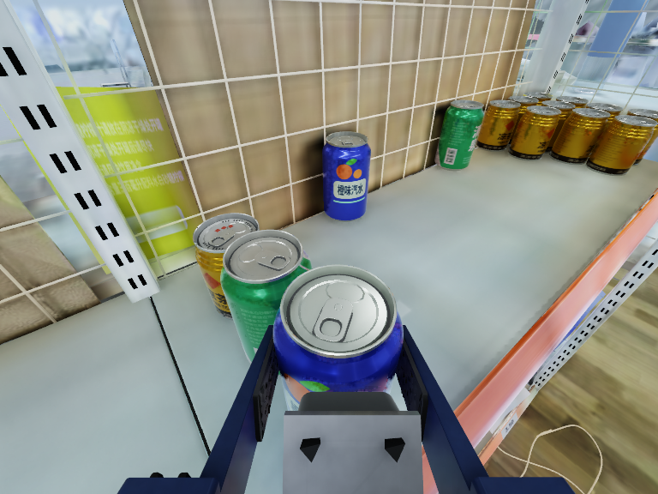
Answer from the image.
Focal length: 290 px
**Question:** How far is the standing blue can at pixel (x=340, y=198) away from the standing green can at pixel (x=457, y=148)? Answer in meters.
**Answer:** About 0.279m

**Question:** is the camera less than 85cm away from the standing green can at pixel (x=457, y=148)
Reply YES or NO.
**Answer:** YES

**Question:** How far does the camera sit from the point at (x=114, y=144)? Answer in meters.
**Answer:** About 0.293m

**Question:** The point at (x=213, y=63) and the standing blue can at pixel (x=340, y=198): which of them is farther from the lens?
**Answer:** The standing blue can at pixel (x=340, y=198)

